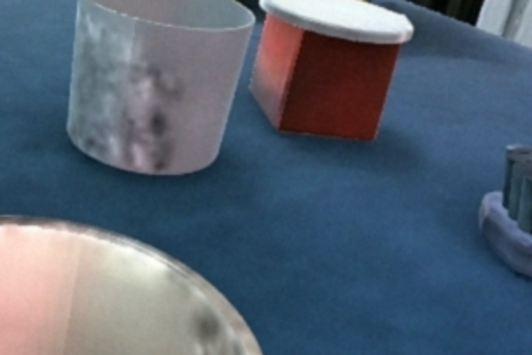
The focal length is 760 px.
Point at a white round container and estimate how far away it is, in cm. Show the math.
Position in the image: (165, 119)
Endpoints: (72, 63), (234, 90)
Size in the image = √((234 - 72)² + (90 - 63)²) = 164 px
True size ≈ 4.8 cm
Distance from the camera = focal length · true size / size in the image = 760 · 4.8 / 164 = 22.2 cm
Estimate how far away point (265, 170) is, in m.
0.240
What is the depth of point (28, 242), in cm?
11.6
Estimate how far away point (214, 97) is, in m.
0.218
